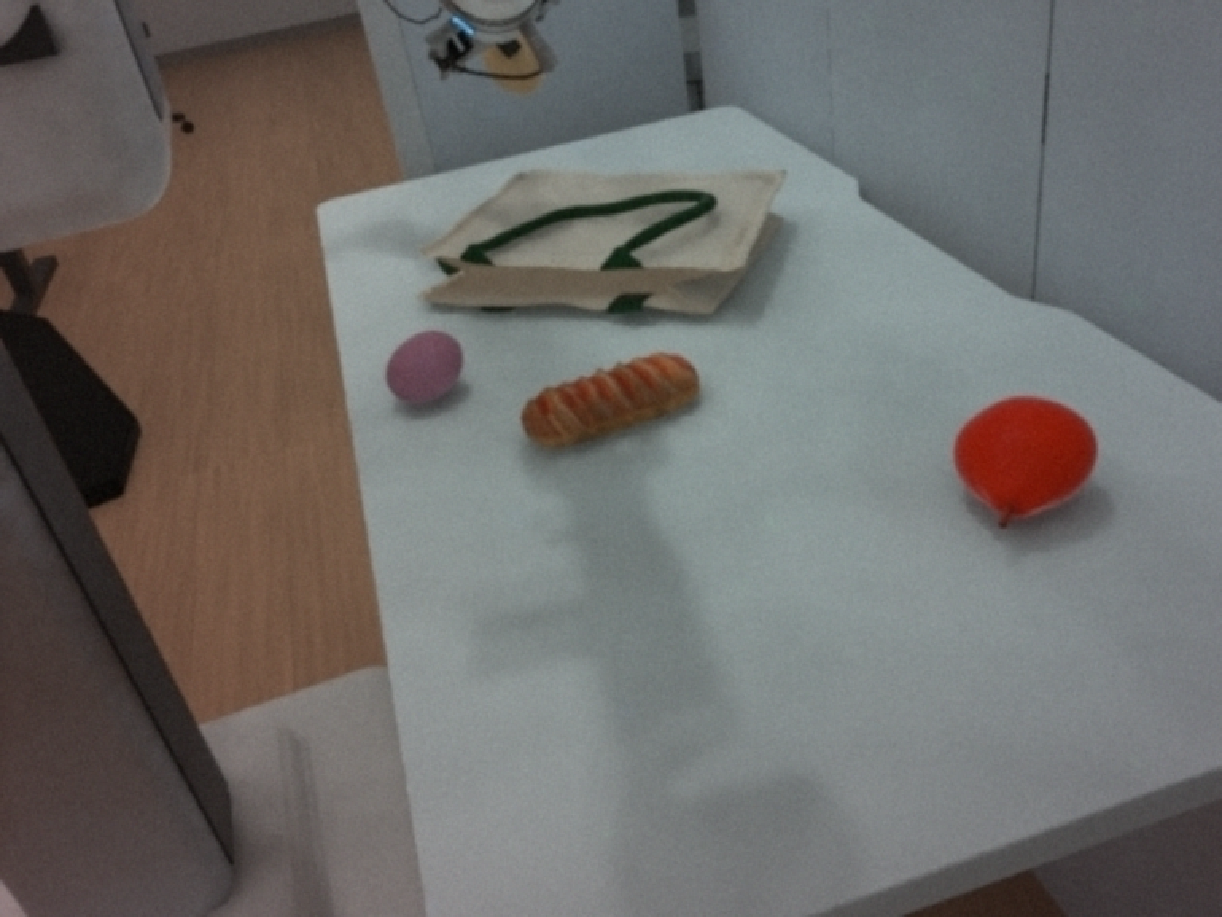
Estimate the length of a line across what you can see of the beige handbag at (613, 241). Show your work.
Actual size ≈ 34.3 cm
Edges: (429, 241), (768, 241)
Size in pixels = 768 - 429 = 339 px
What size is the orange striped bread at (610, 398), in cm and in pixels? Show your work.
Actual size ≈ 14.6 cm
Edges: (523, 429), (696, 369)
Size in pixels = sqrt((696 - 523)^2 + (429 - 369)^2) = 183 px
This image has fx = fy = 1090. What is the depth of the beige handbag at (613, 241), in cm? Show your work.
Distance = focal length * actual size / size in pixels = 1090 * 34.3 / 339 = 110.3 cm
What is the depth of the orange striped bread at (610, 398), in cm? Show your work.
Distance = focal length * actual size / size in pixels = 1090 * 14.6 / 183 = 87.0 cm
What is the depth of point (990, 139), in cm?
95.7
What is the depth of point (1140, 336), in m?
0.842
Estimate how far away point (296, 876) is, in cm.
103.1
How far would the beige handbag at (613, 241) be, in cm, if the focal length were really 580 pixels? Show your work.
Distance = focal length * actual size / size in pixels = 580 * 34.3 / 339 = 58.7 cm
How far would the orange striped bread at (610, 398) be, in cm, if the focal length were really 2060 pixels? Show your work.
Distance = focal length * actual size / size in pixels = 2060 * 14.6 / 183 = 164.3 cm
